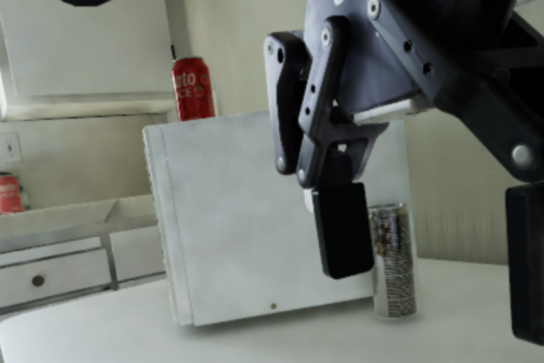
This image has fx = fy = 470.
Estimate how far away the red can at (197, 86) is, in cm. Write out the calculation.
True span ≈ 6.3 cm
Edge pixels: (173, 90), (210, 85)
Apparent span = √((210 - 173)² + (90 - 85)²) = 37 px
Distance = focal length × true span / apparent span = 470 × 6.3 / 37 = 80.0 cm
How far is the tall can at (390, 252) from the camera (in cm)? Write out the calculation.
True span ≈ 15.7 cm
Edge pixels: (386, 204), (396, 320)
Apparent span = √((396 - 386)² + (320 - 204)²) = 116 px
Distance = focal length × true span / apparent span = 470 × 15.7 / 116 = 63.6 cm
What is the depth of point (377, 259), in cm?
62.9
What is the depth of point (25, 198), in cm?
182.1
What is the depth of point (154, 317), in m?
0.819
